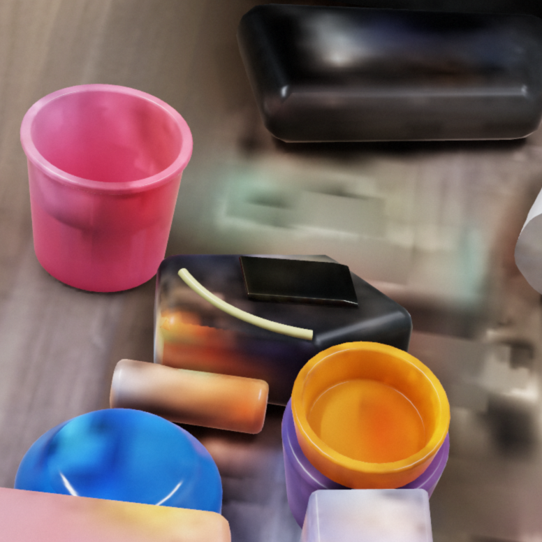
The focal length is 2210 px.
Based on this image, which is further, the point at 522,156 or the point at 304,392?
the point at 522,156

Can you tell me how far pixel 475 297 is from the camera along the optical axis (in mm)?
874

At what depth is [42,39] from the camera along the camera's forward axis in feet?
3.206

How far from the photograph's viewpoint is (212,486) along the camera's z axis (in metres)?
0.744

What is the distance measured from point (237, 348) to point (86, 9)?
262mm

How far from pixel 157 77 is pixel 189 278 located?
18.2 cm

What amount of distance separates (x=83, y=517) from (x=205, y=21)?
369 mm

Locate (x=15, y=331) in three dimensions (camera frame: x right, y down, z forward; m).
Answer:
(-0.097, 0.023, 0.836)

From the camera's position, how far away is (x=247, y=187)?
913 mm

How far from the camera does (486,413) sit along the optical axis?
2.708 feet

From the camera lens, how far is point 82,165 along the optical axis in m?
0.879

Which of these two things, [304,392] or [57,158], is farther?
[57,158]

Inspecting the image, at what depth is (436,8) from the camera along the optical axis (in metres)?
1.014

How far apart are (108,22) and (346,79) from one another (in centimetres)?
13.0

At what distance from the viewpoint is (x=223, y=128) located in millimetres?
941

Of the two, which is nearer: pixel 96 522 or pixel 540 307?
pixel 96 522

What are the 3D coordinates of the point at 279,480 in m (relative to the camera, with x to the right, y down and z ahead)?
(0.003, 0.075, 0.790)
